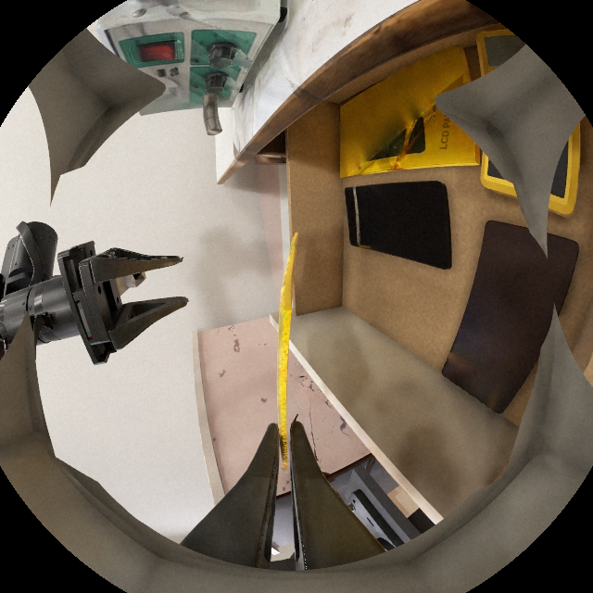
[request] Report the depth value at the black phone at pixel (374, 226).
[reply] Around 24.7 cm
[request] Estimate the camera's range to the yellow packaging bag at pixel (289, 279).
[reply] Around 8.5 cm
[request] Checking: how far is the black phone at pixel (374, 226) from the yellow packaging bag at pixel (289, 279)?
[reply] Around 19.9 cm
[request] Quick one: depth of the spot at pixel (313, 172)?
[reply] Around 27.5 cm
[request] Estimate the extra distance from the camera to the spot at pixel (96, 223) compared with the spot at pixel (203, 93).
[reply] Around 31.5 cm
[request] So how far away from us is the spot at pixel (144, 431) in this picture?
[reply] Around 76.6 cm
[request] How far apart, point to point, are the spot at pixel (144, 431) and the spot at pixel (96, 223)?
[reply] Around 85.8 cm
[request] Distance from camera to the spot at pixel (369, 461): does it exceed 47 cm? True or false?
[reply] False
